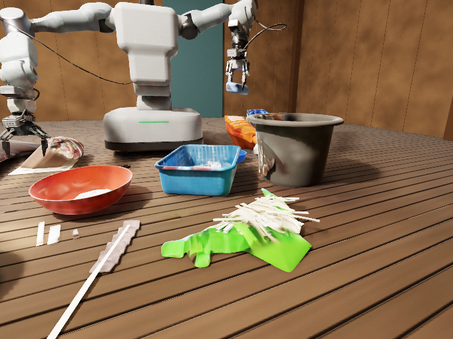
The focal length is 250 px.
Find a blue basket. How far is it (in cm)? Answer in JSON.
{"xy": [199, 181], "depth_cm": 91.3}
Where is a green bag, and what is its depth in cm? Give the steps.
Location: (285, 250)
Endpoints: (172, 241), (310, 248)
Span in pixels = sqrt((310 - 172)**2 + (248 - 241)**2) = 138 px
Actual span ~ 35.5 cm
Distance = focal length * actual span / span in pixels = 250 * 35.5 / 138 = 64.3 cm
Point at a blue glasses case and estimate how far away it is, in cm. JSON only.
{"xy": [235, 89], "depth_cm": 95.4}
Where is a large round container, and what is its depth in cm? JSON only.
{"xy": [285, 158], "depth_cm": 101.1}
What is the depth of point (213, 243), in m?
0.63
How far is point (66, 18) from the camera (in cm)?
111.3
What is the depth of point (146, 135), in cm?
139.8
